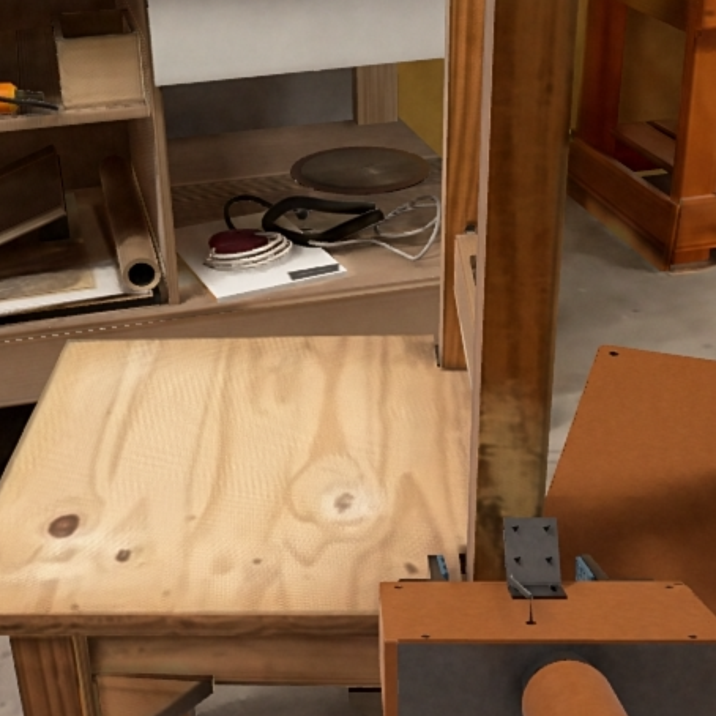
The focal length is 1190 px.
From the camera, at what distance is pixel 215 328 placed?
166.3 centimetres

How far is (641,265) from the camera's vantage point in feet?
7.770

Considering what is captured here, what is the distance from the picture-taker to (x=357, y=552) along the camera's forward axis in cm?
81.7

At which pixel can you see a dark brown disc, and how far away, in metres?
(317, 174), 2.098 metres

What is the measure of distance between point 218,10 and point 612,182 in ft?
4.110

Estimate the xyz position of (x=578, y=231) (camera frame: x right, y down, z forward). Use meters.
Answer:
(0.462, -0.268, 2.527)

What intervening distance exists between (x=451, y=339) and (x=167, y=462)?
0.271 metres

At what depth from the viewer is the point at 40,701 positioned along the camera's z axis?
0.817 meters

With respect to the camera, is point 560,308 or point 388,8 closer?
point 388,8

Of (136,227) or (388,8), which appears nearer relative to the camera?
(388,8)

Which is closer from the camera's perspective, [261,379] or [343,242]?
[261,379]

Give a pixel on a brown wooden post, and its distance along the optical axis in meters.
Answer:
[516,344], 0.688 meters

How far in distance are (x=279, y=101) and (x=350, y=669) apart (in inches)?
73.60

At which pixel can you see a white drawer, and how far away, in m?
(245,5), 1.465 m

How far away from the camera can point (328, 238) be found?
1794 millimetres

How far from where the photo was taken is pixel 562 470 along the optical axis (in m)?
1.294

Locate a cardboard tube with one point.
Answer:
(125, 207)

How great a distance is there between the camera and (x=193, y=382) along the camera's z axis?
40.34 inches

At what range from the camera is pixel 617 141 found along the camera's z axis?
2.684 m

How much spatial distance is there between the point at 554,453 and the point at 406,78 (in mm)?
1074

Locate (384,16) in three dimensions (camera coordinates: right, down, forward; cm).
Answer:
(3.4, -44.0, 152.0)
